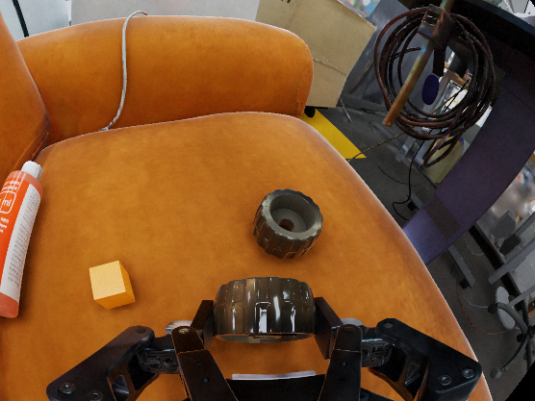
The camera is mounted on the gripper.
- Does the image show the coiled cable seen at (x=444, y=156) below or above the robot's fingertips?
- above
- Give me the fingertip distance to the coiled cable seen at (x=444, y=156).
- 11.5 in
